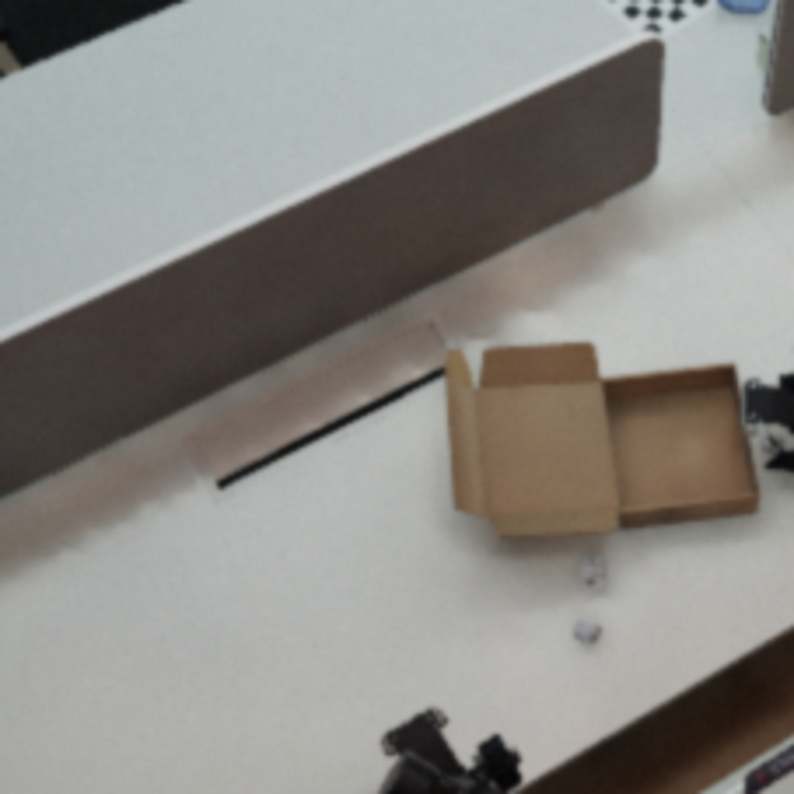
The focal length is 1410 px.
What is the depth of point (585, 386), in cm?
193.5
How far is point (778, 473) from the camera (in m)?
1.935
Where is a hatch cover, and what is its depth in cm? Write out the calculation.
Pixel: (302, 417)
Edge pixels: (206, 458), (440, 341)
Span in pixels = √((440 - 206)² + (458 - 341)²) = 262 px
True span ≈ 36.6 cm
Depth = focal length × true span / span in pixels = 1410 × 36.6 / 262 = 197.0 cm
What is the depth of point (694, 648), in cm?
181.8
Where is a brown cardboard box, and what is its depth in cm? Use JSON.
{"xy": [690, 456], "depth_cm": 194.8}
